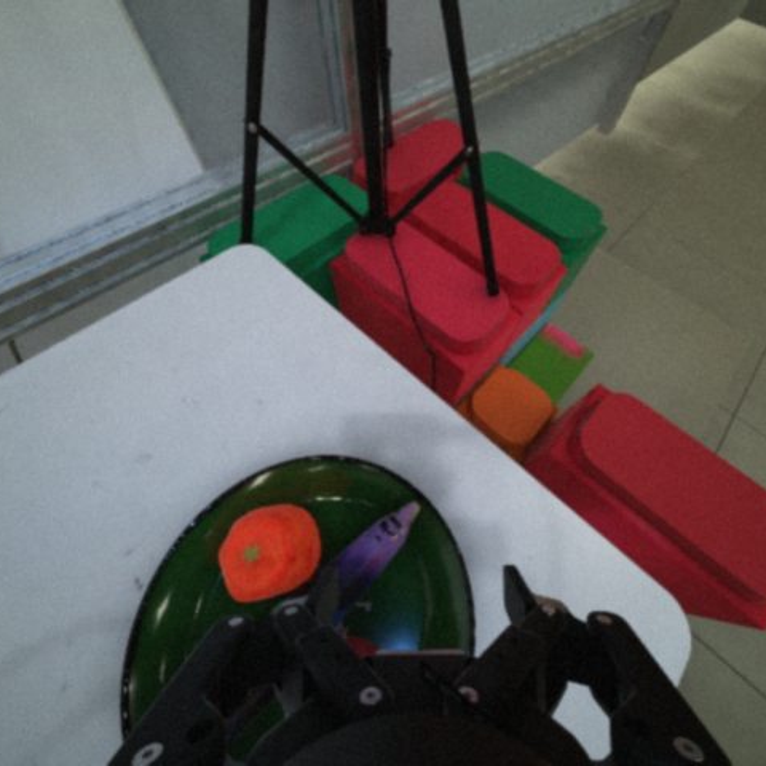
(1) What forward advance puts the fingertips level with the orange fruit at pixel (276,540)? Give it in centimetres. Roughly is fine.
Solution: 3 centimetres.
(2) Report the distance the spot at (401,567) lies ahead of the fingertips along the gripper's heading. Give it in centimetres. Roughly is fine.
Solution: 8 centimetres.
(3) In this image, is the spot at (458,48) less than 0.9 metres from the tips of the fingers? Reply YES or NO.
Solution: YES.
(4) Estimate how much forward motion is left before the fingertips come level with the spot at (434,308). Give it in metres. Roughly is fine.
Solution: 0.30 metres.
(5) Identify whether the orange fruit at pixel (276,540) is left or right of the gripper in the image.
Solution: Left.
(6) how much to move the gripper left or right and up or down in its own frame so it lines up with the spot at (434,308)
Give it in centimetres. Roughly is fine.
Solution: 2 centimetres to the right and 24 centimetres up.
